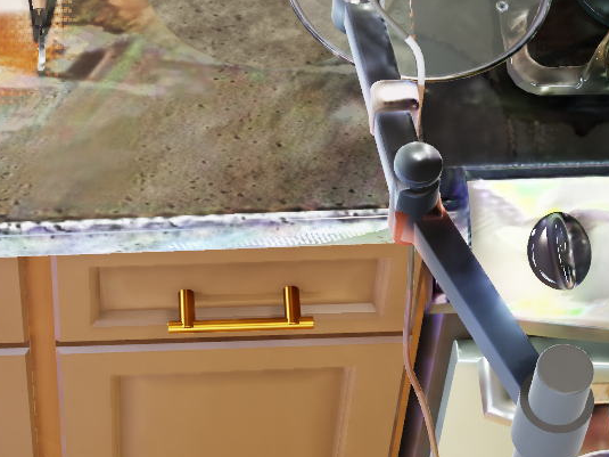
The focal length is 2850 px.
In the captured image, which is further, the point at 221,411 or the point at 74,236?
the point at 221,411

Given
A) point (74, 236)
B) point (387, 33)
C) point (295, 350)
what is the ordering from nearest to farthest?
point (387, 33) → point (74, 236) → point (295, 350)

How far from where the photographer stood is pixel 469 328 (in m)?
1.65

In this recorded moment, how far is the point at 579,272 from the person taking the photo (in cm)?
204.4

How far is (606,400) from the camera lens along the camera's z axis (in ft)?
6.83

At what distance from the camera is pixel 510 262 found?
80.66 inches

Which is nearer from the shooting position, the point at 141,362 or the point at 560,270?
the point at 560,270

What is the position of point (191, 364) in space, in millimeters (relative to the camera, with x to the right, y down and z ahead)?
(-89, 107, 2247)

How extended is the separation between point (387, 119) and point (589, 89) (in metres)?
0.43

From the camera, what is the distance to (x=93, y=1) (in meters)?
2.11

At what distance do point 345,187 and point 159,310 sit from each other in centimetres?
22.0

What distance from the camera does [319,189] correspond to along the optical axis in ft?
6.70

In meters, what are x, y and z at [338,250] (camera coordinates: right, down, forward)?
(0.025, 0.016, 2.102)

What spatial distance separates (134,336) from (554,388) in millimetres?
705

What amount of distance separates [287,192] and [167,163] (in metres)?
0.09

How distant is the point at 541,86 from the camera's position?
2.06 m

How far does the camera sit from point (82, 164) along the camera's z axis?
2.04m

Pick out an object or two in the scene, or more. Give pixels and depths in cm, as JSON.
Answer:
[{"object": "stove knob", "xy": [552, 244], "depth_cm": 202.5}]
